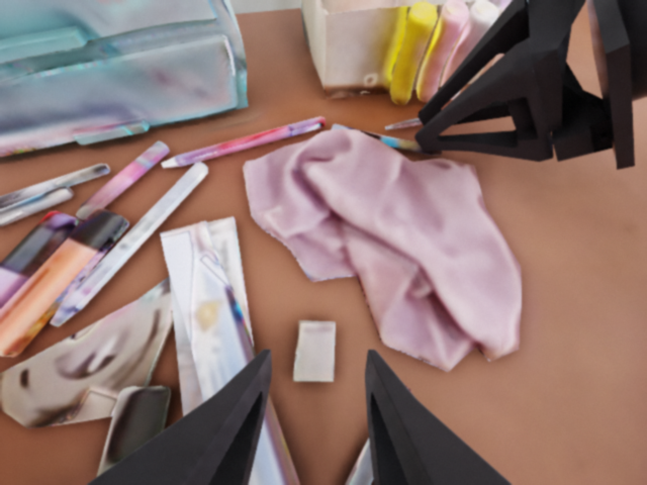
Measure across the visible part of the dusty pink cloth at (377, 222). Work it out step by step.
True span ≈ 18.3 cm
Opposite edges: (334, 129), (445, 370)
Span in pixels = sqrt((445 - 334)^2 + (370 - 129)^2) = 265 px
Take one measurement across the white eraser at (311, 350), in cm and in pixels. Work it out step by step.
True span ≈ 2.1 cm
Opposite edges: (296, 350), (334, 351)
Span in pixels = sqrt((334 - 296)^2 + (351 - 350)^2) = 38 px
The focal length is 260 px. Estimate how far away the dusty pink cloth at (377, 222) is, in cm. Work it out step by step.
Depth = focal length * true span / span in pixels = 260 * 18.3 / 265 = 18.0 cm
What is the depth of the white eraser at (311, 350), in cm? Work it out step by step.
Depth = focal length * true span / span in pixels = 260 * 2.1 / 38 = 14.4 cm
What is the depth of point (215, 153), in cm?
21.3
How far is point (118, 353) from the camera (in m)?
0.151
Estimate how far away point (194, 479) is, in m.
0.050
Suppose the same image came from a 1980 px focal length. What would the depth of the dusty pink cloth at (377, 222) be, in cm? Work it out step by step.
Depth = focal length * true span / span in pixels = 1980 * 18.3 / 265 = 136.7 cm
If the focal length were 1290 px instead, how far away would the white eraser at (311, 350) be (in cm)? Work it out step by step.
Depth = focal length * true span / span in pixels = 1290 * 2.1 / 38 = 71.3 cm
